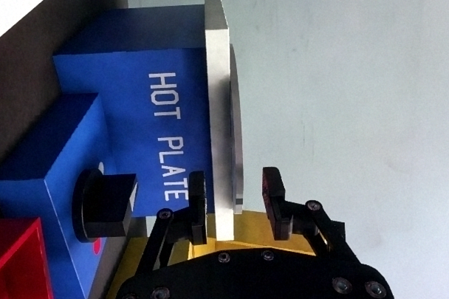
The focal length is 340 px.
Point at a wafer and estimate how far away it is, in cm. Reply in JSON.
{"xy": [233, 101], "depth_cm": 17.3}
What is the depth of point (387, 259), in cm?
73.0
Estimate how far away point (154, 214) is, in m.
0.244
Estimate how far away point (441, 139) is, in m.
0.686
